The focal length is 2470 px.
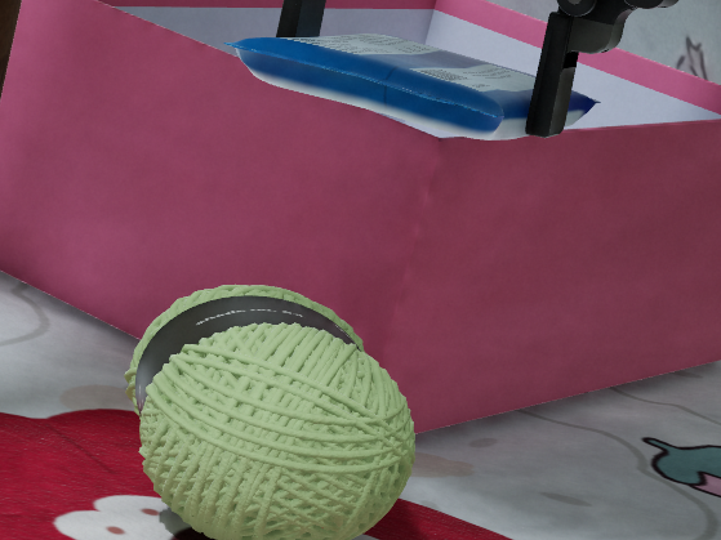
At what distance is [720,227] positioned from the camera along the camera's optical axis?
40.60 inches

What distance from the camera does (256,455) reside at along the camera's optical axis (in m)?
0.683

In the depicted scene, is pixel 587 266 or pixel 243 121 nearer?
pixel 243 121

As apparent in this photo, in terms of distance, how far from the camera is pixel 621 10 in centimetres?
73.8

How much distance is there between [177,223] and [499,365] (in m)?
0.131

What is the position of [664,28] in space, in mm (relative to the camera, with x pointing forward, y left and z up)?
(1293, -159, 126)

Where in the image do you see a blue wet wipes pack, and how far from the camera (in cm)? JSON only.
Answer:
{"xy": [444, 79], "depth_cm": 72.2}

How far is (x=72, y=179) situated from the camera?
0.923 m

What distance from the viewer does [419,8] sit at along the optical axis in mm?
1149

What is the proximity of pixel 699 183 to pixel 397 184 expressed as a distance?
0.669 feet

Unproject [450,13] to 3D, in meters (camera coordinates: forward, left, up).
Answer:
(1.154, -0.042, 0.120)

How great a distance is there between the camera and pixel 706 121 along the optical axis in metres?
0.985

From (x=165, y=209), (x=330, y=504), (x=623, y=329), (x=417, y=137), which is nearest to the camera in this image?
(x=330, y=504)

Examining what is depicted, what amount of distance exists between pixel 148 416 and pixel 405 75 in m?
0.123

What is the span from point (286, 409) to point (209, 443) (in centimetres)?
2.4

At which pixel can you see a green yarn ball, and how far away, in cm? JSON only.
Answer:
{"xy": [249, 375], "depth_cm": 68.9}

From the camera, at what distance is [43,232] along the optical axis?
3.063ft

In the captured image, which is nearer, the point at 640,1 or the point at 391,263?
the point at 640,1

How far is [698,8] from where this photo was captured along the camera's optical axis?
131.1cm
